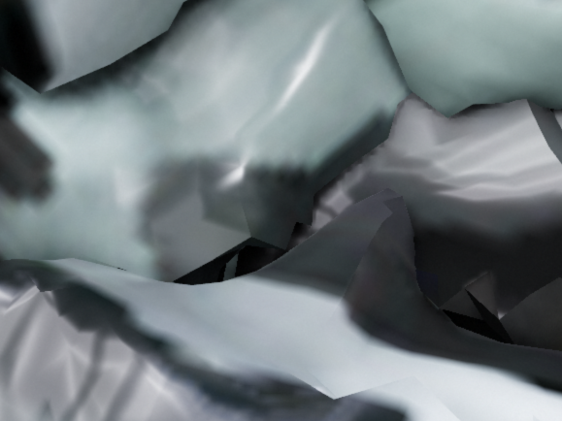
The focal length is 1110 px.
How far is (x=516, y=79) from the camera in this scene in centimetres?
25.9

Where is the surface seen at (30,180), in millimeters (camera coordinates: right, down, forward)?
(-54, -6, 239)

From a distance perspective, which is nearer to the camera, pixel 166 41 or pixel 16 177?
pixel 16 177

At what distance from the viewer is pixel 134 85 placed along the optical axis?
260 millimetres

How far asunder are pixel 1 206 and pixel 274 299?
60 millimetres

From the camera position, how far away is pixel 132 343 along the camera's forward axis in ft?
0.670

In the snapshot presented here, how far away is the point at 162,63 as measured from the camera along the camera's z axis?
0.261 m

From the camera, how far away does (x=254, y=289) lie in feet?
0.762

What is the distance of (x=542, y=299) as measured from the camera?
0.787ft

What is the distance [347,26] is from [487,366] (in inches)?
3.64

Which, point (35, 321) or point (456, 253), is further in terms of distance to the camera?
point (456, 253)

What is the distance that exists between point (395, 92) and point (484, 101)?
22 millimetres

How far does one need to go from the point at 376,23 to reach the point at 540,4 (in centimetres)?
3.9

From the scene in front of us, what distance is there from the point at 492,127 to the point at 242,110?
63mm

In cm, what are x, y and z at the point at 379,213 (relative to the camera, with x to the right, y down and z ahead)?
(2.2, 0.1, 25.2)

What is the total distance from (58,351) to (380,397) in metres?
0.063

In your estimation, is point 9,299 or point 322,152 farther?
point 322,152

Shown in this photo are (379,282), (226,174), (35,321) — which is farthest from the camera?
(226,174)

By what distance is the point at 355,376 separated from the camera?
206 mm

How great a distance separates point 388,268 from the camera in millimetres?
237

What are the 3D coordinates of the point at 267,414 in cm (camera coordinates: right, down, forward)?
(-0.2, 3.3, 18.2)

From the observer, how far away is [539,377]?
0.201 metres

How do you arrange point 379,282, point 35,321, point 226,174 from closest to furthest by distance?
point 35,321 < point 379,282 < point 226,174
